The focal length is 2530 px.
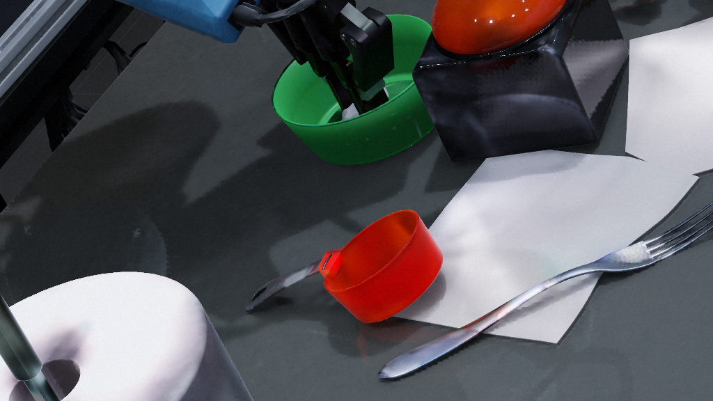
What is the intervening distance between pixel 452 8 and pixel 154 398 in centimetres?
48.3

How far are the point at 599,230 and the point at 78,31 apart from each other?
2.570 ft

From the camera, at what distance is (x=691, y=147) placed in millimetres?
1550

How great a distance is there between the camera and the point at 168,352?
1.20 meters

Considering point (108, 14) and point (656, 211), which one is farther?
point (108, 14)

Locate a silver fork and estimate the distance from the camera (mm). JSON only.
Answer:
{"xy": [414, 357], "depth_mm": 1491}

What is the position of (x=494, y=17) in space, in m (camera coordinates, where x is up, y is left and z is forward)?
(0.114, -0.086, 1.566)

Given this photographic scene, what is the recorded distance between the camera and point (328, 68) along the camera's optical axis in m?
1.70

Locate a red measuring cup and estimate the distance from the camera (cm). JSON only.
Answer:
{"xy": [375, 273], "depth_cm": 150.1}

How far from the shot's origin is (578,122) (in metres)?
1.58

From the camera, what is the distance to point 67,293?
4.209ft

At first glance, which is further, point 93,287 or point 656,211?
point 656,211

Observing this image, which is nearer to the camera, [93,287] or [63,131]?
[93,287]

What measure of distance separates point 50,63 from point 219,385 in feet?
3.25

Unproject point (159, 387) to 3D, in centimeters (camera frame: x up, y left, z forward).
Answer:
(-8.7, 9.2, 118.4)

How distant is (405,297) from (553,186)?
0.13 metres

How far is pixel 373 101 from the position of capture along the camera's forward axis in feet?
5.56

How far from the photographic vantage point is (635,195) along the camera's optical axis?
153.4 cm

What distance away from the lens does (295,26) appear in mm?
1670
